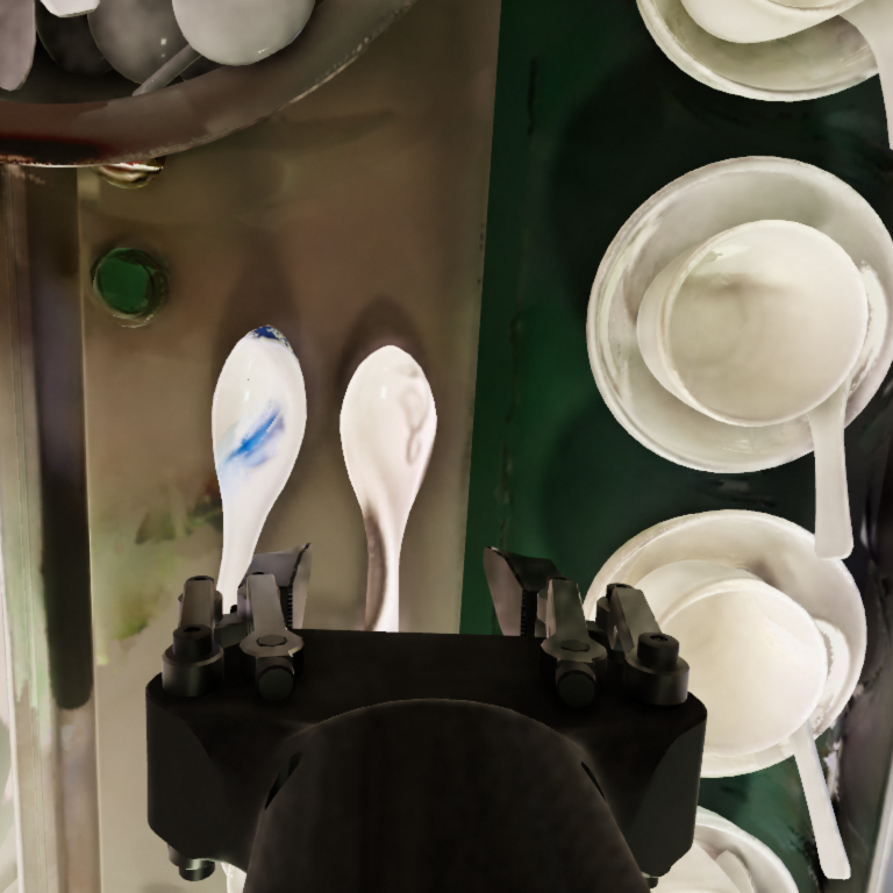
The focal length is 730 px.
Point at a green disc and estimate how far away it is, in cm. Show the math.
Location: (143, 293)
Endpoints: (87, 287), (169, 287)
Size in the image = 169 - 87 = 82 px
True size: about 3.0 cm
Depth = focal length * true size / size in the image = 730 * 3.0 / 82 = 26.7 cm
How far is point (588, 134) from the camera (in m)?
0.302
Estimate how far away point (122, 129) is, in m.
0.177
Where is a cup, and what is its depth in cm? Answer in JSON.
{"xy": [761, 344], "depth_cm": 29.6}
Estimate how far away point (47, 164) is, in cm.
18.1
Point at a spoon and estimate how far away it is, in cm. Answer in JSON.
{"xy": [838, 540], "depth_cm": 25.0}
